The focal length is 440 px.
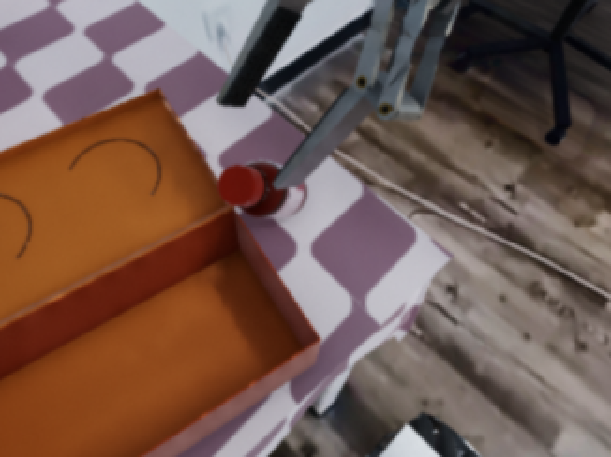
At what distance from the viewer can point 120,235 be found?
0.326 metres

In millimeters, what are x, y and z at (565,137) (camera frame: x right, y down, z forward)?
(820, -297, 1439)

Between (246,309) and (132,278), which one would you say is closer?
(132,278)

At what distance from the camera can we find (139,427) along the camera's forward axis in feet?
1.051

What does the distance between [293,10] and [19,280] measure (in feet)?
0.851

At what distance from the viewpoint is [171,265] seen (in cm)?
34.4

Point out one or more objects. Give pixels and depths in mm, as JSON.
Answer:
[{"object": "open orange box", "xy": [105, 306], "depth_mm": 335}]

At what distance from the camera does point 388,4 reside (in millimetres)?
193

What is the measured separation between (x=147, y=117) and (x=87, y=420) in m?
0.242

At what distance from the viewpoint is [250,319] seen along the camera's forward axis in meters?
0.362

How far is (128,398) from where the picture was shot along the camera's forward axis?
32.9 centimetres

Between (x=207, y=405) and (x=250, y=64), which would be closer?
(x=250, y=64)

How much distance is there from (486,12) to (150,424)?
183.4cm

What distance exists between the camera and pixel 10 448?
309 millimetres

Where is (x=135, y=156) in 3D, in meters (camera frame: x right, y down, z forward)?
(-0.141, -0.061, 0.355)

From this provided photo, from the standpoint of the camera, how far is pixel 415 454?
2.364 feet

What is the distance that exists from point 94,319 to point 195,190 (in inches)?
4.99
